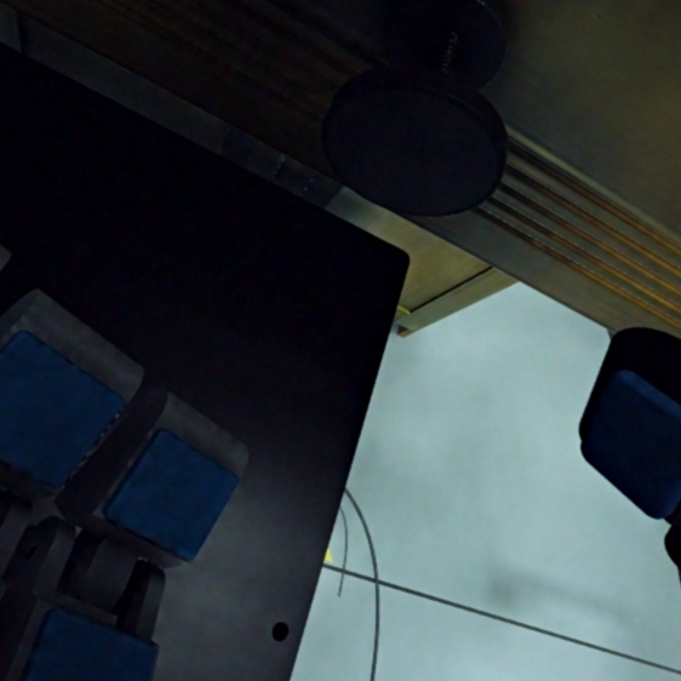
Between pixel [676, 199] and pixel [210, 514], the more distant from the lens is pixel [676, 199].
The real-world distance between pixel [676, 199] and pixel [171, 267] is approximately 30.4 centimetres.
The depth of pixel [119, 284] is 35.9 centimetres.
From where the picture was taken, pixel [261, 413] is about 37.5 centimetres away.
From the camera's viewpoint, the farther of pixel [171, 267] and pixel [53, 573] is pixel [171, 267].
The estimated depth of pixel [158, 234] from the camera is 37.6 centimetres.
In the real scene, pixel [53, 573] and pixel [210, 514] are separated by 2.9 centimetres, point to point.
